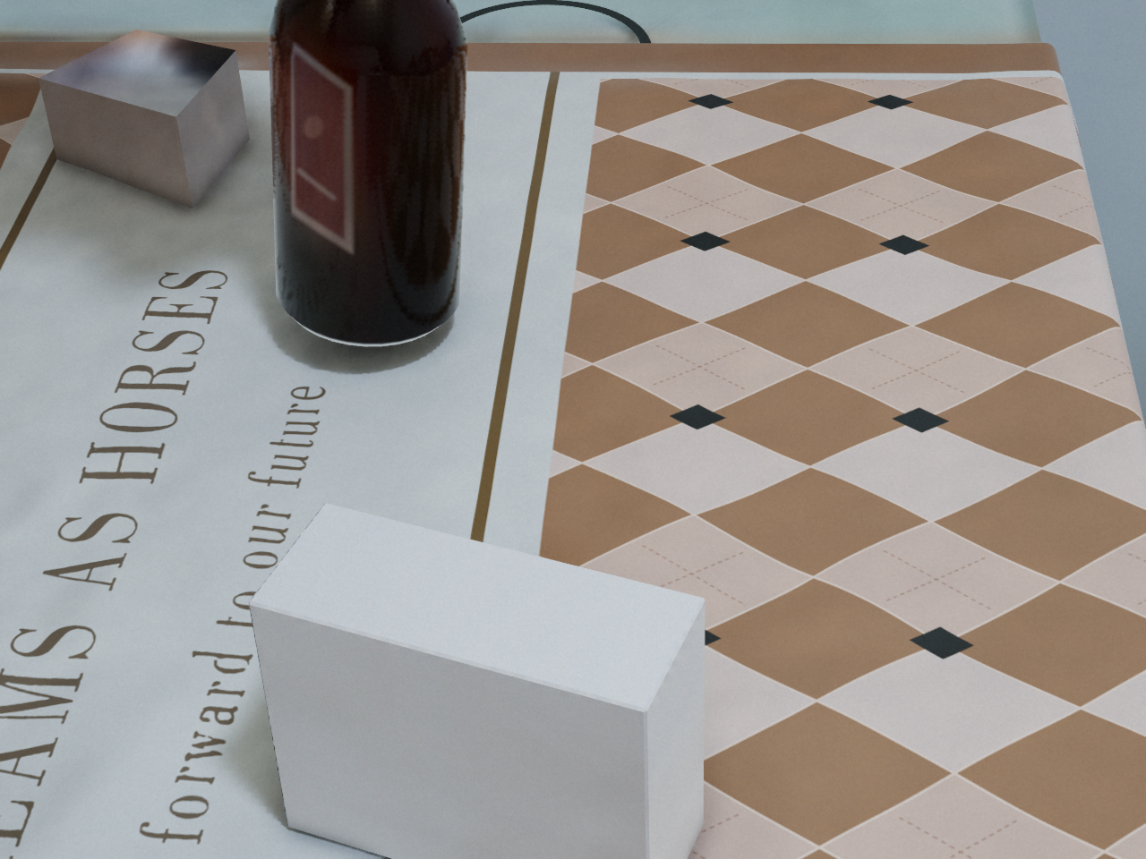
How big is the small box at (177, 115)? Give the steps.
Actual size ≈ 9.3 cm
Edge pixels: (53, 71), (247, 141)
Size in pixels = √((247 − 53)² + (141 − 71)²) = 206 px
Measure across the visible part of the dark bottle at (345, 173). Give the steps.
Actual size ≈ 7.3 cm
Edge pixels: (272, 173), (464, 173)
Size in pixels = 464 − 272 = 192 px
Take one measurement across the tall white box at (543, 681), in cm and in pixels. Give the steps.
Actual size ≈ 12.8 cm
Edge pixels: (262, 680), (704, 683)
Size in pixels = √((704 − 262)² + (683 − 680)²) = 442 px
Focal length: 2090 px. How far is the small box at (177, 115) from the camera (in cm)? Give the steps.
Distance from the camera = focal length × actual size / size in pixels = 2090 × 9.3 / 206 = 94.4 cm
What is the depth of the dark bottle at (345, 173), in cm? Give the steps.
Distance from the camera = focal length × actual size / size in pixels = 2090 × 7.3 / 192 = 79.5 cm
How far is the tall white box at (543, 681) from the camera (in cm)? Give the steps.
Distance from the camera = focal length × actual size / size in pixels = 2090 × 12.8 / 442 = 60.5 cm
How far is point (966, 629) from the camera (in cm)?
70.5
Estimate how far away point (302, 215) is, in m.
0.788
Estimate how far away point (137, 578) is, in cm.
73.8
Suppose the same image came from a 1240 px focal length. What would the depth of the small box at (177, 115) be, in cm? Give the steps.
Distance from the camera = focal length × actual size / size in pixels = 1240 × 9.3 / 206 = 56.0 cm
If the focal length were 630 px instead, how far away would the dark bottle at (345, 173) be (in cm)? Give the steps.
Distance from the camera = focal length × actual size / size in pixels = 630 × 7.3 / 192 = 24.0 cm
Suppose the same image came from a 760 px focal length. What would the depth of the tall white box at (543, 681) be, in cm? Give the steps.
Distance from the camera = focal length × actual size / size in pixels = 760 × 12.8 / 442 = 22.0 cm
